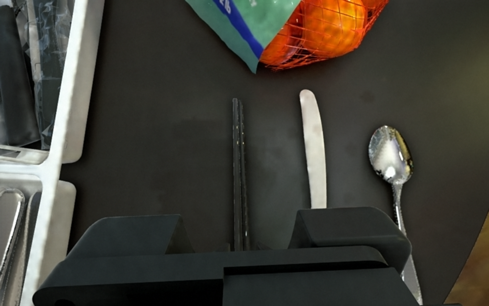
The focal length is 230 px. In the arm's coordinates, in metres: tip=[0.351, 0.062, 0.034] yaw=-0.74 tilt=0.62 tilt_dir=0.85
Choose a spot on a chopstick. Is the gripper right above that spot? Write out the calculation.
Chopstick: at (245, 242)
Spot straight below the gripper: (243, 238)
Error right in the picture ≈ 0.001 m
Error up in the picture ≈ -0.004 m
Picture right, in the arm's axes = (cos(yaw), sin(yaw)) = (cos(-0.74), sin(-0.74)) = (0.738, -0.674)
Picture up, in the arm's axes = (-sin(yaw), cos(yaw)) = (0.674, 0.738)
Move = error right × picture right + error up × picture up = 0.001 × (0.738, -0.674) + (-0.004) × (0.674, 0.738) = (-0.002, -0.004) m
New position = tip + move = (0.351, 0.062) + (-0.002, -0.004) = (0.349, 0.058) m
Distance to move = √((-0.002)² + (-0.004)²) = 0.004 m
Lined up (within 0.02 m)? 0.004 < 0.02, so yes
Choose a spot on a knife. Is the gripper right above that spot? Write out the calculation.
Knife: at (318, 195)
Spot straight below the gripper: (243, 238)
Error right in the picture ≈ 0.063 m
Error up in the picture ≈ 0.030 m
Picture right, in the arm's axes = (cos(yaw), sin(yaw)) = (cos(-0.74), sin(-0.74)) = (0.738, -0.674)
Picture up, in the arm's axes = (-sin(yaw), cos(yaw)) = (0.674, 0.738)
Move = error right × picture right + error up × picture up = 0.063 × (0.738, -0.674) + 0.030 × (0.674, 0.738) = (0.067, -0.020) m
New position = tip + move = (0.351, 0.062) + (0.067, -0.020) = (0.418, 0.042) m
Distance to move = √(0.067² + (-0.020)²) = 0.070 m
Lined up (within 0.02 m)? 0.070 ≥ 0.02, so no
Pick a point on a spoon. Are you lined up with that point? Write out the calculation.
Spoon: at (398, 160)
Spot straight below the gripper: (243, 238)
Error right in the picture ≈ 0.128 m
Error up in the picture ≈ 0.056 m
Picture right, in the arm's axes = (cos(yaw), sin(yaw)) = (cos(-0.74), sin(-0.74)) = (0.738, -0.674)
Picture up, in the arm's axes = (-sin(yaw), cos(yaw)) = (0.674, 0.738)
Move = error right × picture right + error up × picture up = 0.128 × (0.738, -0.674) + 0.056 × (0.674, 0.738) = (0.132, -0.045) m
New position = tip + move = (0.351, 0.062) + (0.132, -0.045) = (0.483, 0.017) m
Distance to move = √(0.132² + (-0.045)²) = 0.139 m
Lined up (within 0.02 m)? 0.139 ≥ 0.02, so no
